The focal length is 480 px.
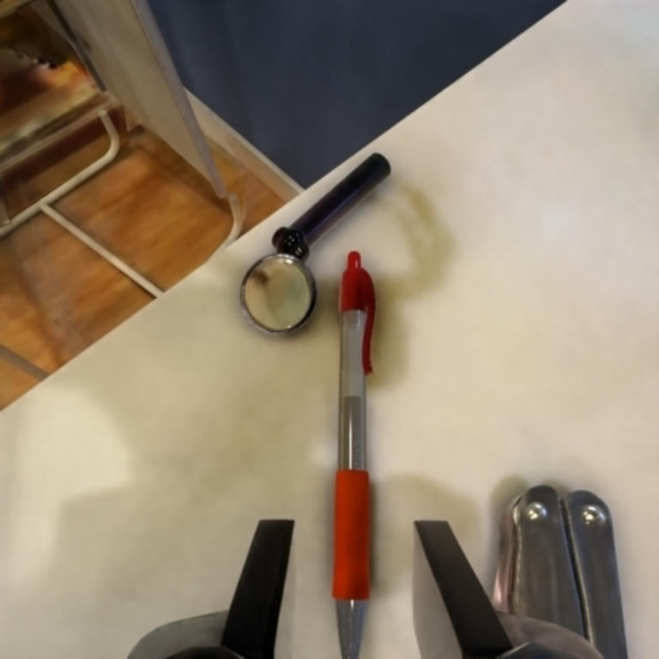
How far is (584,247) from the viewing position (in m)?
0.212

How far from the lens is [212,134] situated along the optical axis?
1.180m

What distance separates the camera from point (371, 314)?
0.182 m

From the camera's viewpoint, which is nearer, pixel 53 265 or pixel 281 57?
pixel 281 57

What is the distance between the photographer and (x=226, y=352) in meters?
0.188

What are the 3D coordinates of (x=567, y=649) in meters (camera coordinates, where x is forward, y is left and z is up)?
(0.062, -0.031, -0.041)

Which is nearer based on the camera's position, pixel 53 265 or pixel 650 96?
pixel 650 96

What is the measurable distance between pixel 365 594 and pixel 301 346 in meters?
0.088

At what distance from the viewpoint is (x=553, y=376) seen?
0.614 ft

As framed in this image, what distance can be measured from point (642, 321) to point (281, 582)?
18.9cm

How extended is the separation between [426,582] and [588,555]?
3.75 inches

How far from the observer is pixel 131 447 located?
173 mm

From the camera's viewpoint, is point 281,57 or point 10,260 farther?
point 10,260

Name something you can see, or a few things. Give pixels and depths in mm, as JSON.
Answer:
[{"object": "furniture", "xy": [142, 80], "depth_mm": 823}]

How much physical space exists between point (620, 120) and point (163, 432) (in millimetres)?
261

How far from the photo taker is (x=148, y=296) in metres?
1.016

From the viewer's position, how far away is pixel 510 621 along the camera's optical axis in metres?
0.068

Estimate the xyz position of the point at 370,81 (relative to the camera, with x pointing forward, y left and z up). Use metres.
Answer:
(0.672, -0.057, 0.346)
